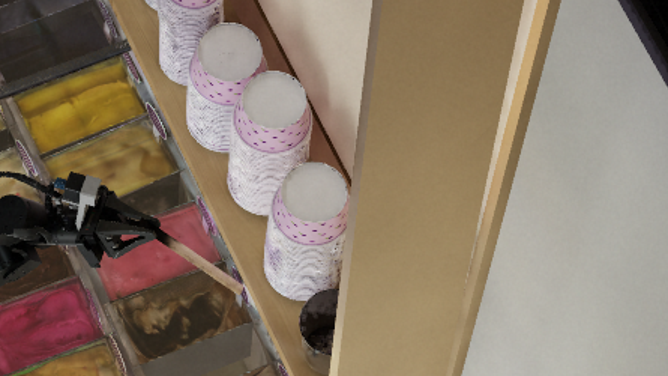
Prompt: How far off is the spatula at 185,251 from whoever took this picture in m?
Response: 4.39 metres.

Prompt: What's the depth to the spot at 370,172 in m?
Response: 3.74 metres.

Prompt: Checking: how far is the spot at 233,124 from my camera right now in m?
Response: 4.55 metres.

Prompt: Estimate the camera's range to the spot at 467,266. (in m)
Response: 4.18 metres.

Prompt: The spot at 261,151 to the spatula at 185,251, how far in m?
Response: 0.23 metres.

